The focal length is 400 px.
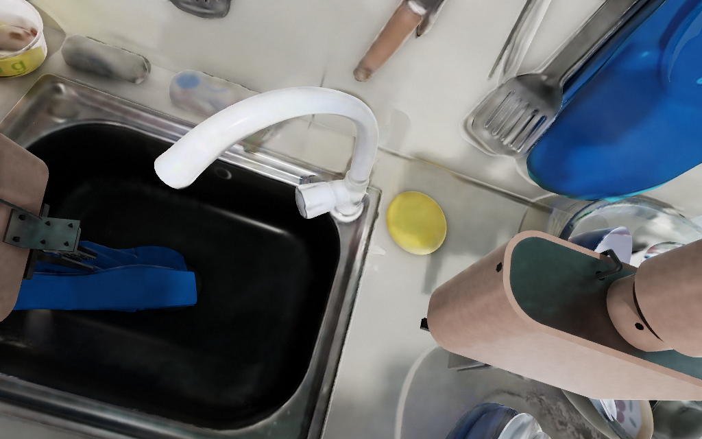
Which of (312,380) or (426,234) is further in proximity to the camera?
(426,234)

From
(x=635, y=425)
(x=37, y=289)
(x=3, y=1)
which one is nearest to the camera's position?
(x=37, y=289)

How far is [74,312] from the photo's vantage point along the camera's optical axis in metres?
0.551

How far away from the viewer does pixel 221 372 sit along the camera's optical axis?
0.564m

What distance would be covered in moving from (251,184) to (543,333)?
485 millimetres

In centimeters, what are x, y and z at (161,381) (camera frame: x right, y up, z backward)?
(-25.6, -21.9, -54.0)

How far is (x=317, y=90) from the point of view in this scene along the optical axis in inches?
11.64

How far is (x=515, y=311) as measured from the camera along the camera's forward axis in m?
0.185

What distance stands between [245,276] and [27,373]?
0.278 meters

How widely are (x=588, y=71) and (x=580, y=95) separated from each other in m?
0.027

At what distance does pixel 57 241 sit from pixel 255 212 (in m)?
0.337

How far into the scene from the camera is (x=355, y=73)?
488 mm

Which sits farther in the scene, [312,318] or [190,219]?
[190,219]

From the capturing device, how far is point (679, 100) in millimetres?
405

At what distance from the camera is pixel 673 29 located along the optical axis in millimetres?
349

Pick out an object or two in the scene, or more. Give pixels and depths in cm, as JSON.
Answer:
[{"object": "blue plastic kitchenware", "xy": [628, 125], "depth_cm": 44.3}, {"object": "yellow disc", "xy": [413, 212], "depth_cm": 57.8}, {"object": "white tap spout", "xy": [244, 121], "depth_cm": 27.3}, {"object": "brown-handled utensil", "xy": [425, 18], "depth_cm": 40.5}]

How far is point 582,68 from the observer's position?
1.380 ft

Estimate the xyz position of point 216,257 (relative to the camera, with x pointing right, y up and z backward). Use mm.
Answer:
(-211, -60, -628)
